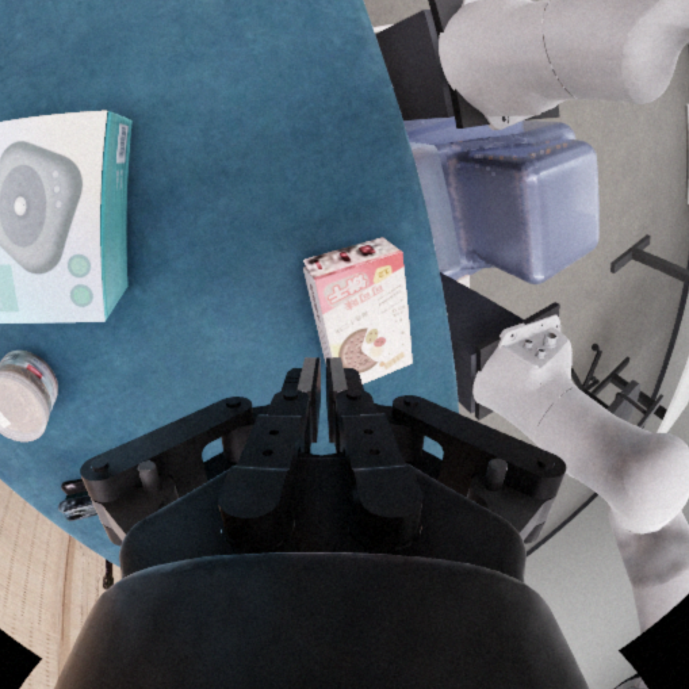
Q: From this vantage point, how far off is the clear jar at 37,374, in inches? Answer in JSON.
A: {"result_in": 11.4}
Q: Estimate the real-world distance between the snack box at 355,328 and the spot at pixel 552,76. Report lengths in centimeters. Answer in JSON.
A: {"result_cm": 33.3}
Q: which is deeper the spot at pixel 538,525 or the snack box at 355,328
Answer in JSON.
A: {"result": "snack box at 355,328"}
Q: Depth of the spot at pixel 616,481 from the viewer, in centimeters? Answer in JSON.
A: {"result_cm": 32.4}
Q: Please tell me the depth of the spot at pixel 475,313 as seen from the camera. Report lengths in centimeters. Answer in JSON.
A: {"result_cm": 65.8}
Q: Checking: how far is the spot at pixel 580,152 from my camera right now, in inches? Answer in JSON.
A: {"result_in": 17.0}
